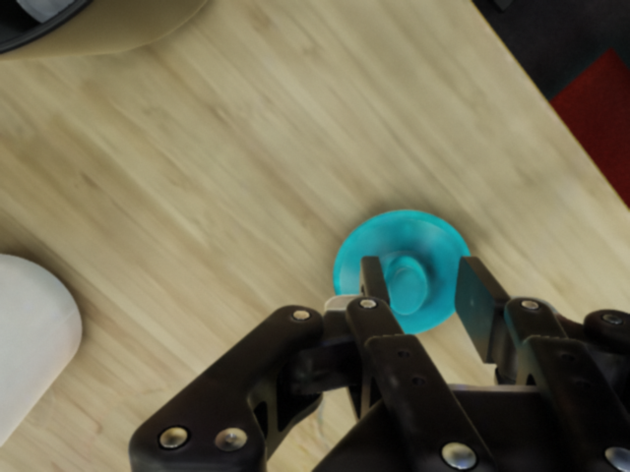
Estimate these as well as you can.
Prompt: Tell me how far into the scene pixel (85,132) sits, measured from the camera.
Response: ~18.5cm.

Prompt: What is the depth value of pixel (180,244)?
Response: ~19.9cm.

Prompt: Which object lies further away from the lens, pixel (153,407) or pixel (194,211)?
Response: Pixel (153,407).

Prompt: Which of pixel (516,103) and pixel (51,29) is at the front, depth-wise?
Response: Pixel (51,29).

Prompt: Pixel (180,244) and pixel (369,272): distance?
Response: ~9.1cm.

